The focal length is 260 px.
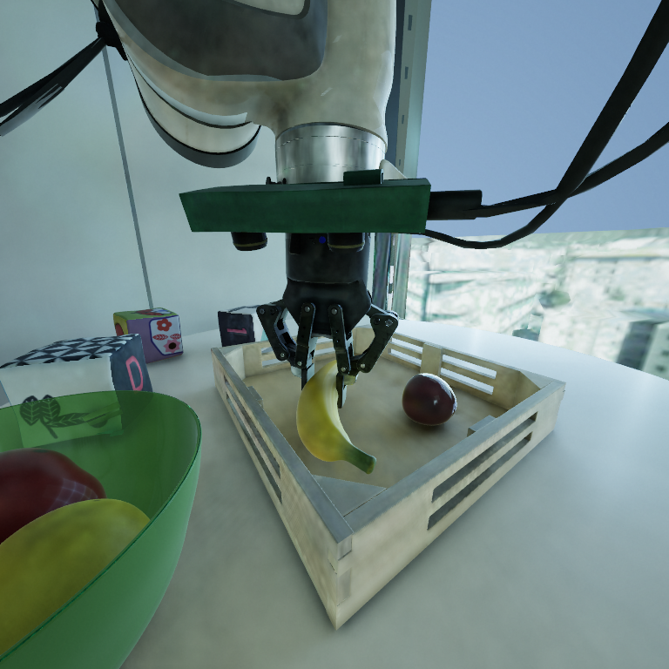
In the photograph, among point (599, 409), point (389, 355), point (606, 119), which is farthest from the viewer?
point (389, 355)

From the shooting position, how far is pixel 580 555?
0.505 ft

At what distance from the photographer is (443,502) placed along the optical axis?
15.5cm

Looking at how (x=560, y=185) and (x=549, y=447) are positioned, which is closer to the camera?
(x=560, y=185)

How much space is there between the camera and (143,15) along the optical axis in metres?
0.119

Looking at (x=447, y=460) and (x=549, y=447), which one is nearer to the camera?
(x=447, y=460)

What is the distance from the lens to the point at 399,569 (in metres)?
0.143

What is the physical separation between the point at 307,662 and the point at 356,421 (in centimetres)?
17.3

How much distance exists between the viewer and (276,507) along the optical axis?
0.178 meters

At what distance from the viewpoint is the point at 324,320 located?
0.236m

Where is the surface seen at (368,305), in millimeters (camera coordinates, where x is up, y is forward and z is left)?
(26, 224, -29)

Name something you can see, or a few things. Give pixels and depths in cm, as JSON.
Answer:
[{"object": "yellow banana", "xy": [323, 415], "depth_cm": 19.8}, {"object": "dark purple fruit", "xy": [418, 402], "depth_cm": 25.7}]

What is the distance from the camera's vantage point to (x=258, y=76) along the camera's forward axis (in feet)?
0.474

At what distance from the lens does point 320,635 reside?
0.119 meters

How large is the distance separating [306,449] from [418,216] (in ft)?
0.669

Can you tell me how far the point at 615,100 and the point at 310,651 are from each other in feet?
0.756

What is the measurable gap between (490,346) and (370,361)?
0.441 metres

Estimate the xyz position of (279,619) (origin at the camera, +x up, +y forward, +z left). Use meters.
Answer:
(-0.138, 0.125, 0.027)
